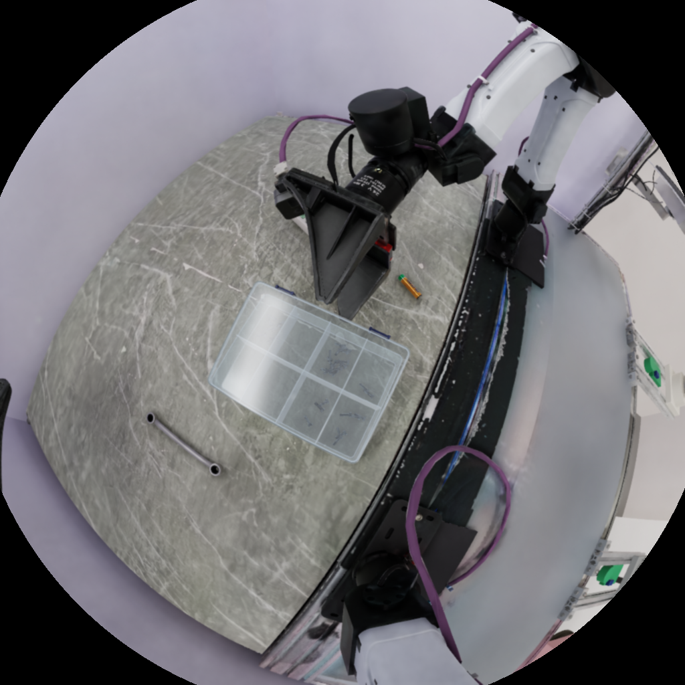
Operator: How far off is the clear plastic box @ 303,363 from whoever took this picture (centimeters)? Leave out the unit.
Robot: 26.5
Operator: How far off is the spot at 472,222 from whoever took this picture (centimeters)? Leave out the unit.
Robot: 42.6
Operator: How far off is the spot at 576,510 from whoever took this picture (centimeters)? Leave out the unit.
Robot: 24.4
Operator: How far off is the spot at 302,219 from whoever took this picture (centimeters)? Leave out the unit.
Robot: 37.8
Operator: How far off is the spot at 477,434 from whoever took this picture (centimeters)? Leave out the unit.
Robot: 28.8
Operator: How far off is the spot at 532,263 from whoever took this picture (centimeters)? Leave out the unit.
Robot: 39.1
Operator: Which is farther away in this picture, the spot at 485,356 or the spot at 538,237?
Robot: spot at 538,237
